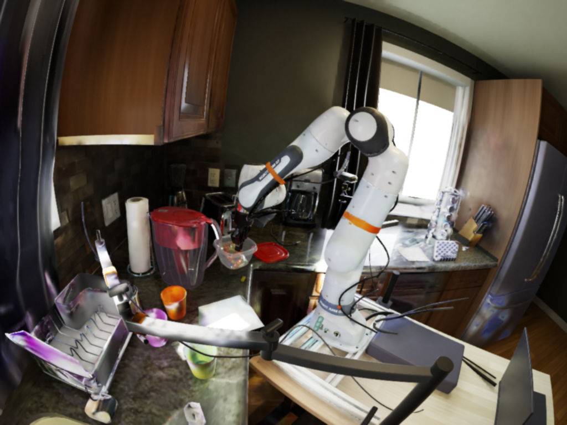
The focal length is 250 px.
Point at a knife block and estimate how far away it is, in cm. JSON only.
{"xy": [464, 235], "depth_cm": 147.2}
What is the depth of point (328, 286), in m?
0.73
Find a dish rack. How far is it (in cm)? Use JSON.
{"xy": [94, 384], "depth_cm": 32.0}
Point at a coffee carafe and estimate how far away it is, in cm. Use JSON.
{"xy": [306, 198], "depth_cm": 140.8}
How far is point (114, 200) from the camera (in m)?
0.89
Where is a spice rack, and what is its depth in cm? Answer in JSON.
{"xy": [444, 232], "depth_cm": 146.5}
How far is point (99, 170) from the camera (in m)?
0.77
